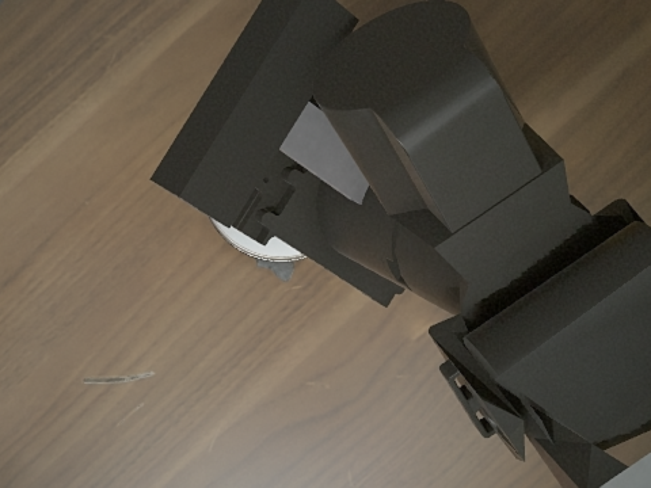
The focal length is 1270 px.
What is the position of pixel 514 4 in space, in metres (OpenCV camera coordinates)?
(0.102, -0.129, 0.692)

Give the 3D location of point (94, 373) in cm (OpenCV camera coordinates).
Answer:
(-12.4, 7.0, 68.1)

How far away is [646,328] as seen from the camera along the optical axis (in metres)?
0.383

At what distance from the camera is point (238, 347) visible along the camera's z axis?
68.3 cm

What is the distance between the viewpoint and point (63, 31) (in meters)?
0.686

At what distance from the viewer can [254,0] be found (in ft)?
2.260

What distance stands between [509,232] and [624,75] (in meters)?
0.311

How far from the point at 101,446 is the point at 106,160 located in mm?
154

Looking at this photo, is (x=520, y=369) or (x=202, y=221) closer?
(x=520, y=369)

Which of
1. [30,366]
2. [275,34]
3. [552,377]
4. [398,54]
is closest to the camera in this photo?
[552,377]

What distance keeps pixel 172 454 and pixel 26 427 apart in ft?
0.263

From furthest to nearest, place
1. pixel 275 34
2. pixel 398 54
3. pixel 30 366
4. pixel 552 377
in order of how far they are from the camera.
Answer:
pixel 30 366 > pixel 275 34 > pixel 398 54 > pixel 552 377

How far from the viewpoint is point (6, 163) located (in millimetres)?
684

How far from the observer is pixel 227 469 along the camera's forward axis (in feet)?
2.233

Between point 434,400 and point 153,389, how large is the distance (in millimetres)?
151

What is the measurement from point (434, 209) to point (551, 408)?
0.074 metres

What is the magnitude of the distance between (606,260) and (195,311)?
330 mm

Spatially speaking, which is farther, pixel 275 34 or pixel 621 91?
pixel 621 91

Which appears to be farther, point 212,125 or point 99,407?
point 99,407

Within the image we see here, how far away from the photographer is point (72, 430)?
26.76 inches

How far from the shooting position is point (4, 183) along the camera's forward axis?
68.3cm

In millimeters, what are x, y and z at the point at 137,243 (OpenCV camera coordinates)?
(-101, 0, 684)

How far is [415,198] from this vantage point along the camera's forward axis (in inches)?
16.57
